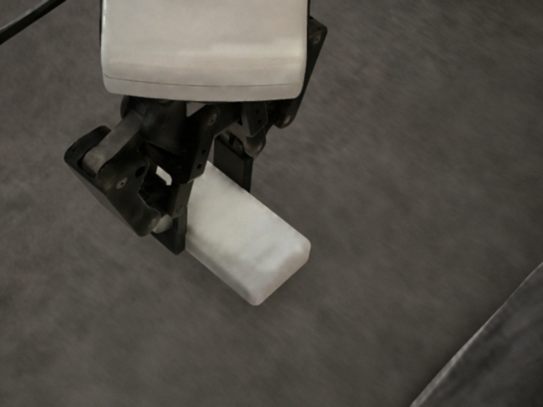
Can you estimate how far the white box at (x=237, y=249) is from pixel (x=294, y=31)? 19.4 cm
Pixel (x=515, y=200) — depth? 57.7 cm
Pixel (x=66, y=68) is it farther from camera than the white box at (x=237, y=249)? True or false? true
If I'm looking through this camera, how far away is pixel (x=304, y=233)? 55.5 cm
Estimate the distance between the camera and pixel (x=382, y=326). 51.9 cm
what's the real distance pixel (x=250, y=78) to pixel (x=25, y=254) 28.8 cm
Taking 30 cm as the threshold, is pixel (x=25, y=254) beyond it from the camera? True or false? true
